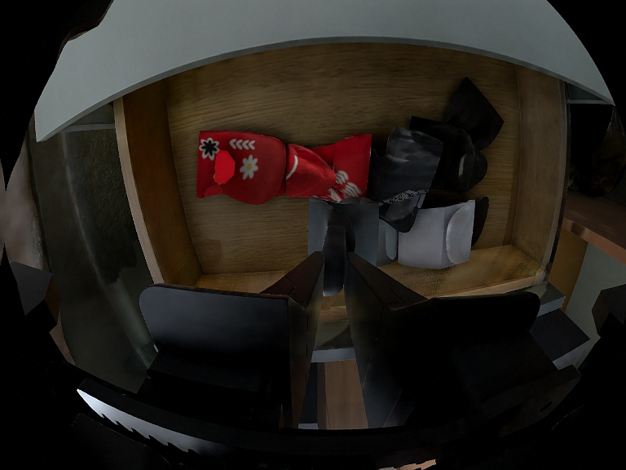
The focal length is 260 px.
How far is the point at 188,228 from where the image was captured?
0.235 meters

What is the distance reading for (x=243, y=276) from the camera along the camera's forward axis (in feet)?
0.808

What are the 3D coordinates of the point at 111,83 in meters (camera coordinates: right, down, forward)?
(-0.096, -0.072, 0.079)

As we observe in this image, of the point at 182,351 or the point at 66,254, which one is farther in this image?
the point at 66,254

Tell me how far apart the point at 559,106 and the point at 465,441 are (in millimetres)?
263

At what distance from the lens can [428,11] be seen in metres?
0.069

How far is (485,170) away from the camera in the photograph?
0.191m

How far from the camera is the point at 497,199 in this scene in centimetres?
22.0

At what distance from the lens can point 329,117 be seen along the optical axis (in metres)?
0.199

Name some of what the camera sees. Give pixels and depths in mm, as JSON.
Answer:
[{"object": "pale sock", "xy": [438, 236], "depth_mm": 206}, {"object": "black sock", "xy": [465, 117], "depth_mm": 181}, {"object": "red patterned sock", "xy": [346, 167], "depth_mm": 192}]

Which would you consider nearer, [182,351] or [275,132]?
[182,351]

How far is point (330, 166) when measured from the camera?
0.678 feet

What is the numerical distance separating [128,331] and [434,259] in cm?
39.6

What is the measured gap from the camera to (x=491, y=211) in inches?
8.85

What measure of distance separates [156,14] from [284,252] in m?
0.214

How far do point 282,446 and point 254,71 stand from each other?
9.24 inches

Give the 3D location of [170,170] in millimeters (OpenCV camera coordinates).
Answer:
(-131, -60, 205)

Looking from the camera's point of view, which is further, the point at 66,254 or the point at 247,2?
the point at 66,254
